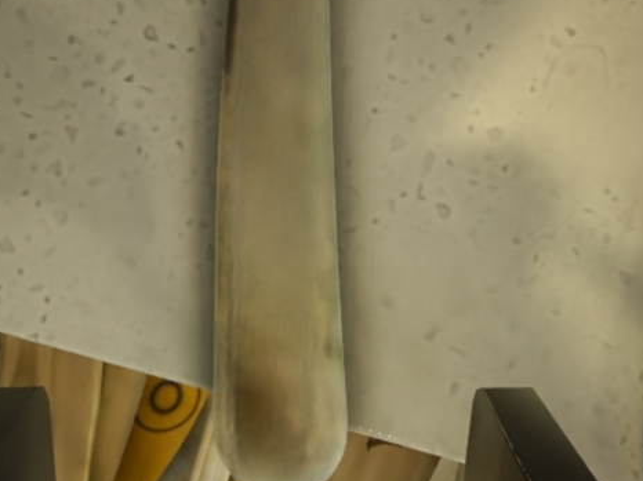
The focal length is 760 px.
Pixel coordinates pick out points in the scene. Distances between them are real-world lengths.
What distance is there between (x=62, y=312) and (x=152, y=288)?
20mm

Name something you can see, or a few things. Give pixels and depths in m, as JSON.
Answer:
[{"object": "wooden utensil", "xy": [280, 31], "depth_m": 0.156}]

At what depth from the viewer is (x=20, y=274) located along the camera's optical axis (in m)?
0.165

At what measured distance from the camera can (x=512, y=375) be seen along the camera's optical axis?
0.168 m

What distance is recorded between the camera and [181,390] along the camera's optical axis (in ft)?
1.018

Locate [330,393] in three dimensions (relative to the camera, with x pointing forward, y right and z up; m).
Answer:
(0.155, 0.002, -0.032)

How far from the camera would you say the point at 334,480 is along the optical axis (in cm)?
27.6

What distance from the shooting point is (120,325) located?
0.166 m

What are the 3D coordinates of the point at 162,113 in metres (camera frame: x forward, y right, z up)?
(0.168, -0.035, 0.028)

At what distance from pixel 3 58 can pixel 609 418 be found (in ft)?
0.512

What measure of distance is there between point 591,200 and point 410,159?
4.1 centimetres

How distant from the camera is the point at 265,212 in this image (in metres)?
0.155

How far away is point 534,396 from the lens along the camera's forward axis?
0.269ft

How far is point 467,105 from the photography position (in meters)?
0.170
